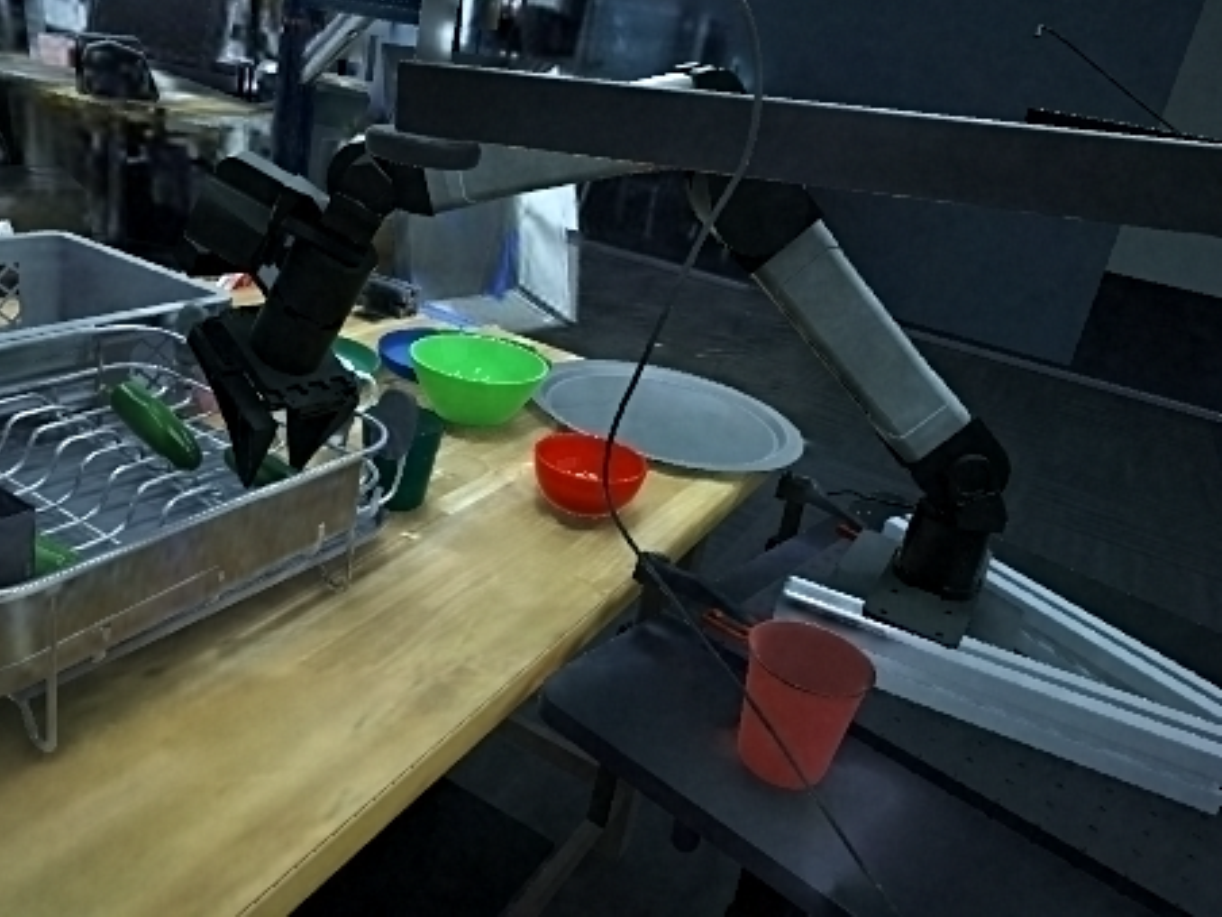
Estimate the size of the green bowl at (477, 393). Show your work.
True span ≈ 13.2 cm
Opposite edges: (419, 381), (540, 381)
Span in pixels = 540 - 419 = 121 px
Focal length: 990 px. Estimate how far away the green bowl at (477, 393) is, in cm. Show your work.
Depth = focal length · true span / span in pixels = 990 · 13.2 / 121 = 108.0 cm
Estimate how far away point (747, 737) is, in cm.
62.9
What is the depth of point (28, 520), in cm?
50.8
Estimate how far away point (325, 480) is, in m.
0.69
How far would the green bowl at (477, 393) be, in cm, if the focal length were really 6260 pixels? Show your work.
Depth = focal length · true span / span in pixels = 6260 · 13.2 / 121 = 682.9 cm
